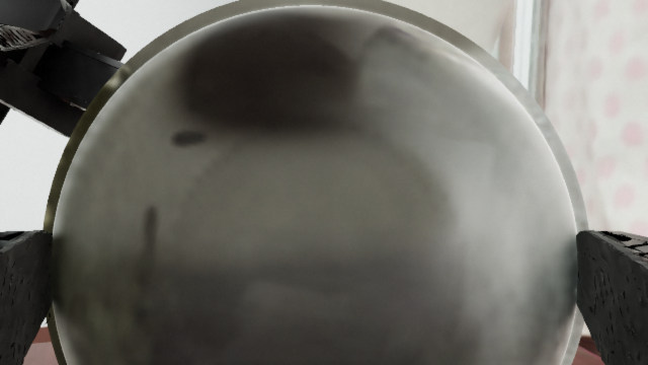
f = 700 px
Range to pixel (66, 274)?
a) 106 millimeters
b) 55 millimeters
Answer: a
Range to pixel (320, 143)?
a) 103 millimeters
b) 186 millimeters
Answer: a
Range to pixel (314, 312)?
a) 158 millimeters
b) 248 millimeters
c) 101 millimeters
d) 64 millimeters
Answer: c
Range to pixel (157, 198)?
a) 436 millimeters
b) 102 millimeters
c) 211 millimeters
d) 49 millimeters
Answer: b
Range to pixel (222, 250)?
a) 101 millimeters
b) 413 millimeters
c) 204 millimeters
d) 835 millimeters
Answer: a
Range to pixel (54, 208)?
a) 68 millimeters
b) 140 millimeters
c) 33 millimeters
d) 16 millimeters
Answer: b
Check whether the distance from the camera to pixel (562, 261) exceeds 66 millimeters.
a) Yes
b) No
Answer: a
If I drew a straight line from pixel (562, 261) to pixel (157, 198), how long would it be?
a) 37 millimeters
b) 62 millimeters
Answer: b
